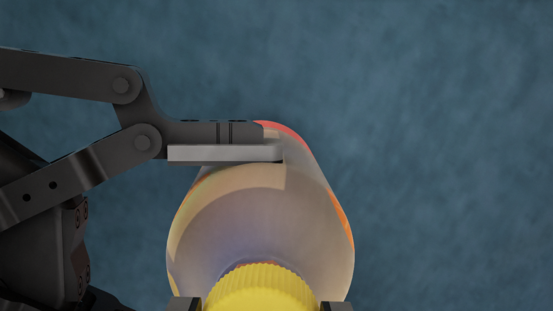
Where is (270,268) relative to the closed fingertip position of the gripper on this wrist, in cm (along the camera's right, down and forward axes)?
(0.3, -1.7, 0.8)

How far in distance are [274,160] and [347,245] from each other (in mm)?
36

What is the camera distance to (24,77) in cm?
20.1

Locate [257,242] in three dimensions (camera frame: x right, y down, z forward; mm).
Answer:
(-5, 24, 180)

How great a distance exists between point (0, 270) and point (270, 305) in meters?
0.111

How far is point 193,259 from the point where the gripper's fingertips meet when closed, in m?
0.047

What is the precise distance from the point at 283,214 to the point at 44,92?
84 millimetres

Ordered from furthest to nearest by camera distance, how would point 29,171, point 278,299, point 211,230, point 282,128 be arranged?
point 282,128, point 29,171, point 211,230, point 278,299

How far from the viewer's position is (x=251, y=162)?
0.692ft

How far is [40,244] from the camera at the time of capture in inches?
8.27

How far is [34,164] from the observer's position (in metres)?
0.212

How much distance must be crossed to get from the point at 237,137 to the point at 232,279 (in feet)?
0.227

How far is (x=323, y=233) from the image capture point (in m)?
0.191

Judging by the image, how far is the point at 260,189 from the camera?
0.193 m

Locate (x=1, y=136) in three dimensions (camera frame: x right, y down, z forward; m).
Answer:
(-0.092, -0.006, 0.220)

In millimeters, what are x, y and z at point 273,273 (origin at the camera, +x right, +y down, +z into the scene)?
(-1, 28, 154)

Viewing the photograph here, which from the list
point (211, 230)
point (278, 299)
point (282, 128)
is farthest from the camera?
point (282, 128)

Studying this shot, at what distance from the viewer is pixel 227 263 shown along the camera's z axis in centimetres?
17.7

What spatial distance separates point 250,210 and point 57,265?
2.79 inches

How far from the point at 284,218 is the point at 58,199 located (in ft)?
0.236

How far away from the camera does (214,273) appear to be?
180 millimetres

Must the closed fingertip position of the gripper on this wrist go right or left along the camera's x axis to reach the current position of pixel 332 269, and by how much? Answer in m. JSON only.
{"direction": "right", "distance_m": 0.020}

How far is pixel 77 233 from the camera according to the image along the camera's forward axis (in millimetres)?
216

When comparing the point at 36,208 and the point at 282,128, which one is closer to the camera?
the point at 36,208

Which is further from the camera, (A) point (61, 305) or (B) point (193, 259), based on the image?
(A) point (61, 305)
